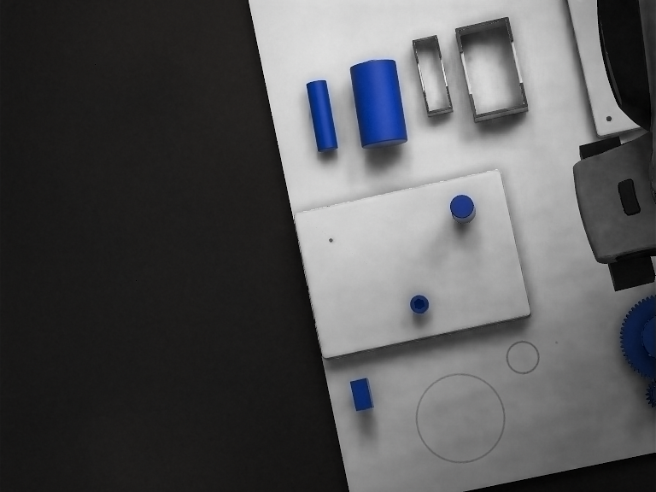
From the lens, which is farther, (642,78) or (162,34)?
(162,34)

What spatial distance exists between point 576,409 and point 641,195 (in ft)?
0.85

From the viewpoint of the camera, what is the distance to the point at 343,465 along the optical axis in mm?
1448

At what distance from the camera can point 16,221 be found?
4.886 feet

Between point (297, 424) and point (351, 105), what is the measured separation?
23.2cm

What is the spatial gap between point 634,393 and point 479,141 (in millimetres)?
209

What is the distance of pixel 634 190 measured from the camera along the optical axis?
121.3 cm

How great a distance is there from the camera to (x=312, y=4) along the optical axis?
1.47 meters

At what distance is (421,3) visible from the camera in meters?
1.46

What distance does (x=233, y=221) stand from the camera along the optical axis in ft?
4.83

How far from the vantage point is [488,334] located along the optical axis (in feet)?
4.72

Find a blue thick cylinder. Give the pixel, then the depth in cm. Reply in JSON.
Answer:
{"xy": [383, 84], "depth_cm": 142.9}

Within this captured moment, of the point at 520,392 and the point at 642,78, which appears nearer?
the point at 642,78

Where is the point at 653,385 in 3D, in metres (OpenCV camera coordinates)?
(0.226, 0.097, 1.412)

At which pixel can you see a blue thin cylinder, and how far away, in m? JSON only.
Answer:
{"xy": [315, 91], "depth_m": 1.452}

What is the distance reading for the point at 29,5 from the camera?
150.2cm

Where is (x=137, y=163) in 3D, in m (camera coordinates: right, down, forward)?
(-0.140, -0.060, 1.483)

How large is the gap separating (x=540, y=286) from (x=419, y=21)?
0.688 feet
